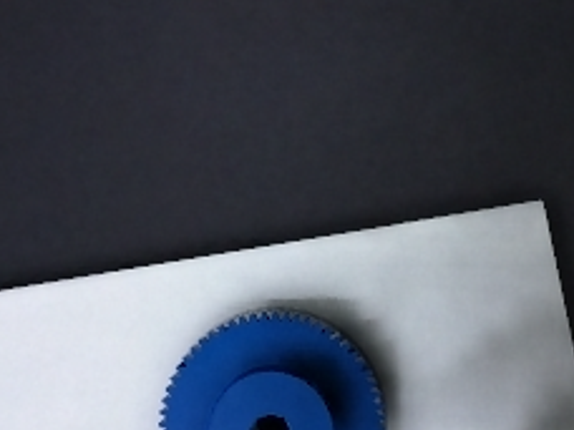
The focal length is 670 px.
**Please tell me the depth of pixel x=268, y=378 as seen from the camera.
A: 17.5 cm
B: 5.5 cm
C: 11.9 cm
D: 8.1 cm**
A: 17.5 cm

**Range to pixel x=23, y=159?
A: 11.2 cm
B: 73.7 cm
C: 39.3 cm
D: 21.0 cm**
D: 21.0 cm

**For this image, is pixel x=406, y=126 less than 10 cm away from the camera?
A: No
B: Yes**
A: No

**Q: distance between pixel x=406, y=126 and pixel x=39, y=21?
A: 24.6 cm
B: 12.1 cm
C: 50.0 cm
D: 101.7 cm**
B: 12.1 cm

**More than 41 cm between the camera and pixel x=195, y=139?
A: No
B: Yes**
A: No

